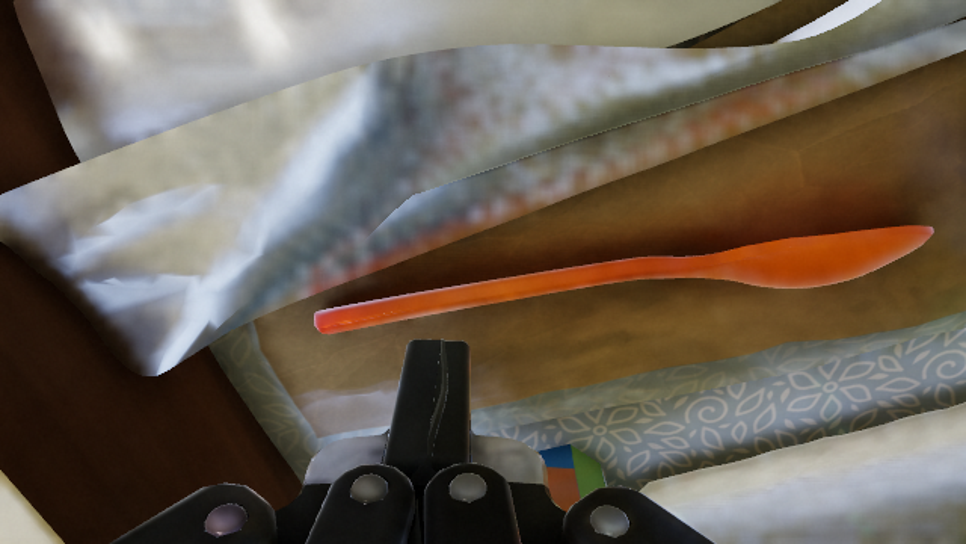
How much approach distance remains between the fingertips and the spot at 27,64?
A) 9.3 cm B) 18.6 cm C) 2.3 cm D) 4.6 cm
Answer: D
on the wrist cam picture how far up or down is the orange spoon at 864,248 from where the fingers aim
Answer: 1.4 cm up
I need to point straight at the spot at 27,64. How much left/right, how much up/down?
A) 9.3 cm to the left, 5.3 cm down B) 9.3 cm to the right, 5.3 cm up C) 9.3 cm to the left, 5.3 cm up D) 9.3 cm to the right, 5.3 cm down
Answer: C
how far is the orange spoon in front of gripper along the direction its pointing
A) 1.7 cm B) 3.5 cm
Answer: B
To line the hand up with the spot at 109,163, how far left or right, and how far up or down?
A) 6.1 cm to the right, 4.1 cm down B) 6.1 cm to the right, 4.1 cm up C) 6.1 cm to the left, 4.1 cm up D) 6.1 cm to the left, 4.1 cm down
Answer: C
